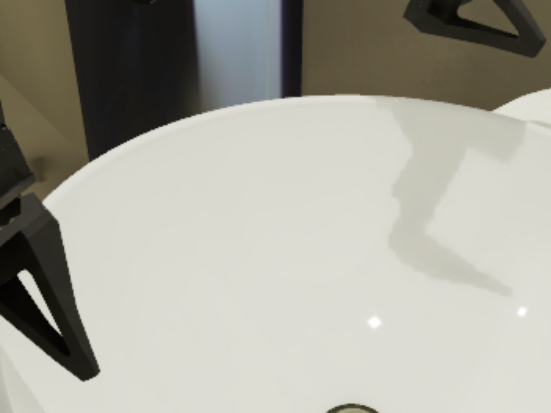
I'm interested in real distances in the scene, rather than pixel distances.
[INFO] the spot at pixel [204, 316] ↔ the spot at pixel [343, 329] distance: 11 centimetres
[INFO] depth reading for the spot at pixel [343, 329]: 63 centimetres
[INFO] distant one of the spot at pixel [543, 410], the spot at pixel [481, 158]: the spot at pixel [481, 158]
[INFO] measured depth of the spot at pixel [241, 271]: 63 centimetres
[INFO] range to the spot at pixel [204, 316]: 60 centimetres
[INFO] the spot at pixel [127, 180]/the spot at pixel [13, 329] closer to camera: the spot at pixel [13, 329]
